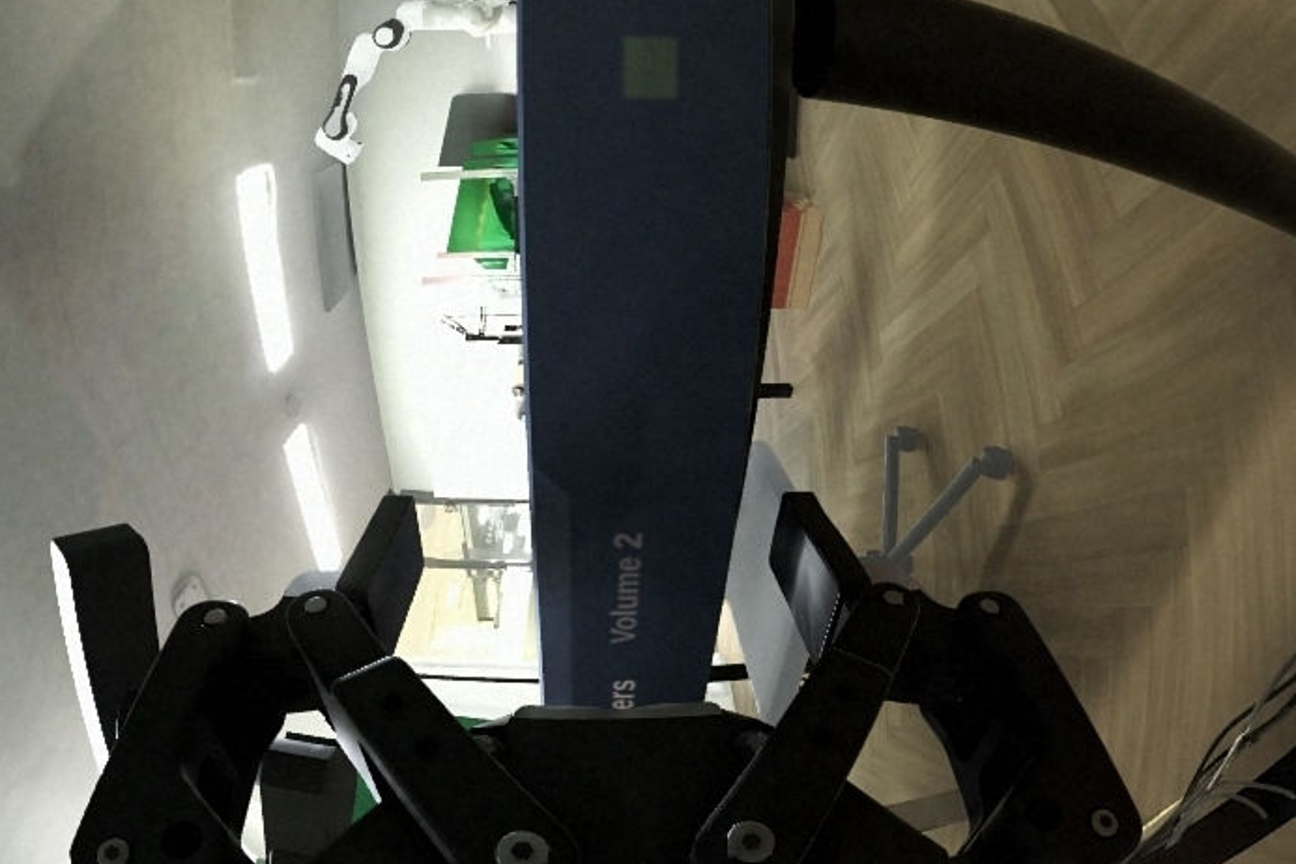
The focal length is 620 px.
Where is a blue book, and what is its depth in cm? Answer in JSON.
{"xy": [614, 249], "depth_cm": 9.7}
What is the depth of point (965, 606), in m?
0.091
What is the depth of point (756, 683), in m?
1.074
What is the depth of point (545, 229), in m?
0.096
